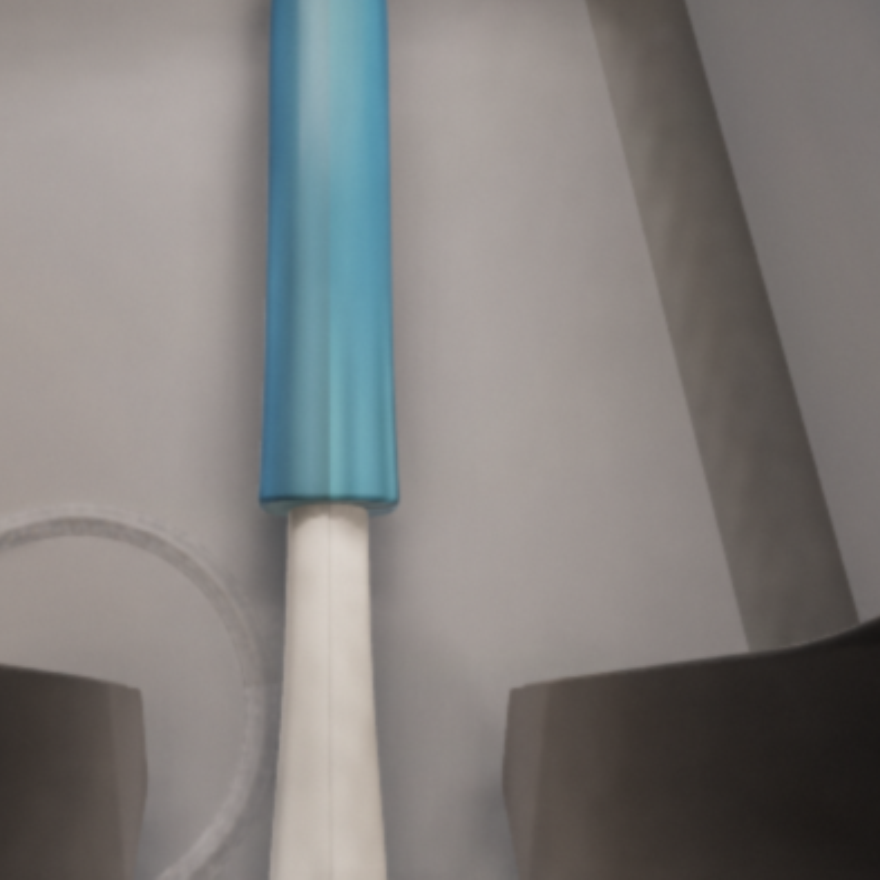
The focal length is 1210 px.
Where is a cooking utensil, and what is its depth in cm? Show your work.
Location: (347, 311)
Endpoints: (261, 393), (394, 393)
Span in the image = 394 - 261 = 133 px
Physical span ≈ 1.3 cm
Distance = focal length * physical span / span in the image = 1210 * 1.3 / 133 = 11.8 cm
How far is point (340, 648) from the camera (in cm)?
10.9
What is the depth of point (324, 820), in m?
0.10
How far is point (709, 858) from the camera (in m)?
0.06
